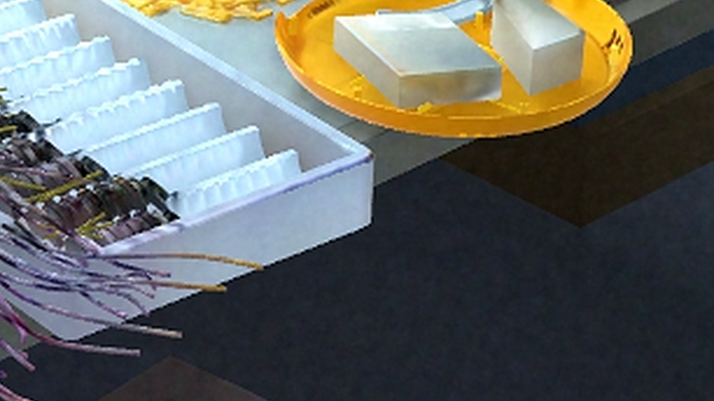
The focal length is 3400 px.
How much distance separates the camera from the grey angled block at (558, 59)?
6 feet.
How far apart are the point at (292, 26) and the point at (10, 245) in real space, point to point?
1 foot.
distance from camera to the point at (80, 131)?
6 feet.
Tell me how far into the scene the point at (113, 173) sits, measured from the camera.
6 feet.
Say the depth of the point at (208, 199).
5 feet.
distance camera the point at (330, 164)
5 feet.
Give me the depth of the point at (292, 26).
6 feet.
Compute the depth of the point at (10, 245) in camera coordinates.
5 feet.
